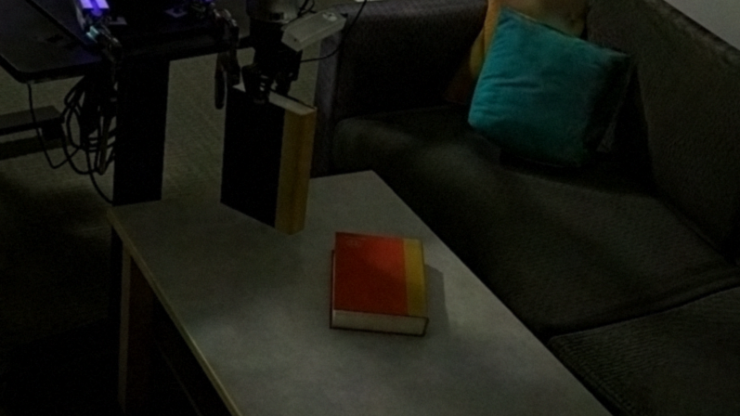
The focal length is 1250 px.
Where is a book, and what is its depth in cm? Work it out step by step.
Position in the image: (266, 161)
Endpoints: (259, 220), (273, 89)
Size in pixels = √((273 − 259)² + (220 − 89)²) = 132 px
True size ≈ 24.6 cm
Depth = focal length × true size ÷ size in pixels = 1250 × 24.6 ÷ 132 = 233.0 cm
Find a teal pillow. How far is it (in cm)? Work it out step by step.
Position in the image: (561, 113)
Endpoints: (482, 69), (610, 120)
Size in pixels = √((610 − 482)² + (120 − 69)²) = 138 px
True size ≈ 30.6 cm
Depth = focal length × true size ÷ size in pixels = 1250 × 30.6 ÷ 138 = 277.2 cm
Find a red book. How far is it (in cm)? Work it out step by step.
Position in the image: (392, 278)
Endpoints: (330, 279), (426, 288)
Size in pixels = √((426 − 330)² + (288 − 279)²) = 96 px
True size ≈ 17.4 cm
Depth = focal length × true size ÷ size in pixels = 1250 × 17.4 ÷ 96 = 226.6 cm
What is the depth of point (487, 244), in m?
2.456
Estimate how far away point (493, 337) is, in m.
2.115
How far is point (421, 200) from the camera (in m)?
2.579
